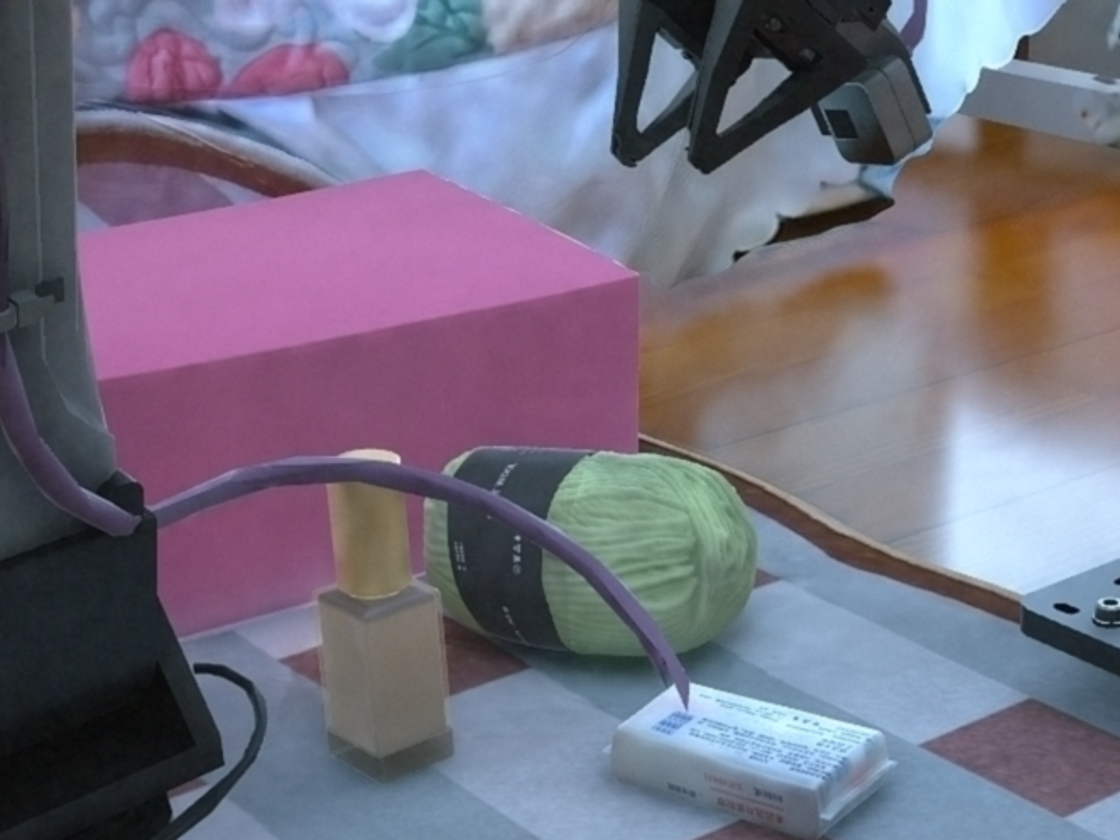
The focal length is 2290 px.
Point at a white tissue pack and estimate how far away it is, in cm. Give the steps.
Location: (759, 749)
Edge pixels: (622, 725), (871, 793)
Size in pixels = √((871 - 622)² + (793 - 725)²) = 258 px
Real size ≈ 8.4 cm
Depth = focal length × real size / size in pixels = 2290 × 8.4 / 258 = 74.6 cm
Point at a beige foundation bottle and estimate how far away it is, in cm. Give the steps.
Location: (392, 670)
Edge pixels: (376, 598), (392, 780)
Size in pixels = √((392 - 376)² + (780 - 598)²) = 183 px
Real size ≈ 6.4 cm
Depth = focal length × real size / size in pixels = 2290 × 6.4 / 183 = 80.1 cm
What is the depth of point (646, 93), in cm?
115.3
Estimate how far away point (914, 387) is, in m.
1.125
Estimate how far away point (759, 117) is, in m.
0.944
